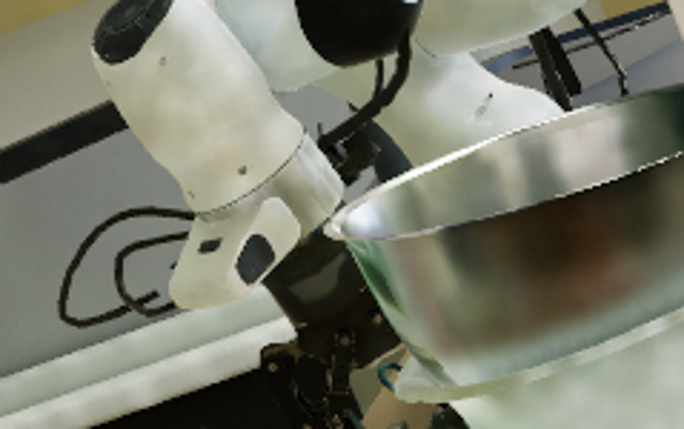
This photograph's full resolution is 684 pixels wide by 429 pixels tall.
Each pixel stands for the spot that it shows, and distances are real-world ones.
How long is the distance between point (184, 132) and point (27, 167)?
691mm

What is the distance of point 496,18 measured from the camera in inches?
156.79

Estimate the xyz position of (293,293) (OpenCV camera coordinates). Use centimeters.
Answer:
(-3.1, 5.0, 367.4)

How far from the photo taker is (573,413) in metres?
2.82

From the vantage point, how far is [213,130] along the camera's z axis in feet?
11.87

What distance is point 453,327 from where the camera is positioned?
2817mm

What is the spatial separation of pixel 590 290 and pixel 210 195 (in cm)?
88.4

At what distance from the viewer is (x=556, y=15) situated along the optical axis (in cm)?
399.2

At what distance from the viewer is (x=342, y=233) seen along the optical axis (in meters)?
2.89

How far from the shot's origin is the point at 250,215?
363.4cm

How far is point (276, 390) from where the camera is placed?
3.72 meters

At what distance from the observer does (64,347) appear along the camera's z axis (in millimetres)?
5286

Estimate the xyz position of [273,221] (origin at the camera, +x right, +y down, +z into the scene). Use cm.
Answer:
(-4.3, 0.4, 363.5)

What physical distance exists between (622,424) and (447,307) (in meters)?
0.10

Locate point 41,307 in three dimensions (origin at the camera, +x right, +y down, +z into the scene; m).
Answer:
(-0.273, 0.085, 5.278)
